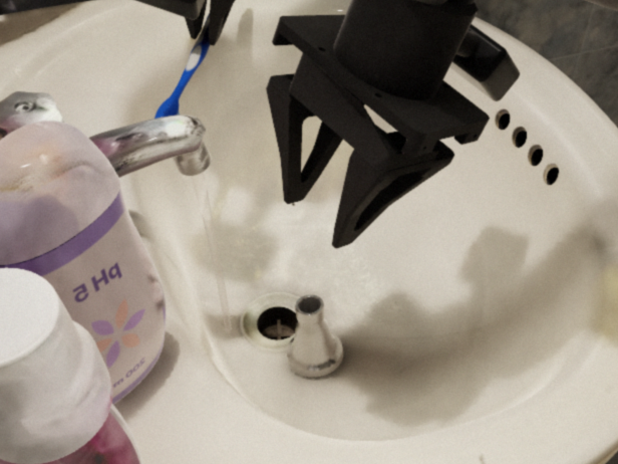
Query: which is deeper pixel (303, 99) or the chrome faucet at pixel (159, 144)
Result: The chrome faucet at pixel (159, 144)
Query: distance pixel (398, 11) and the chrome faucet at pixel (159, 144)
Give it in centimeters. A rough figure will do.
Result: 17 cm
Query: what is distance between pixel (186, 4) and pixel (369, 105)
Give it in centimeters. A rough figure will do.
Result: 14 cm
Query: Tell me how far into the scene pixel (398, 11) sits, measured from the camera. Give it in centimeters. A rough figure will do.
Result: 36 cm
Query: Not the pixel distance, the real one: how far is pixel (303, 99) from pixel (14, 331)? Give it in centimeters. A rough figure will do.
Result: 22 cm
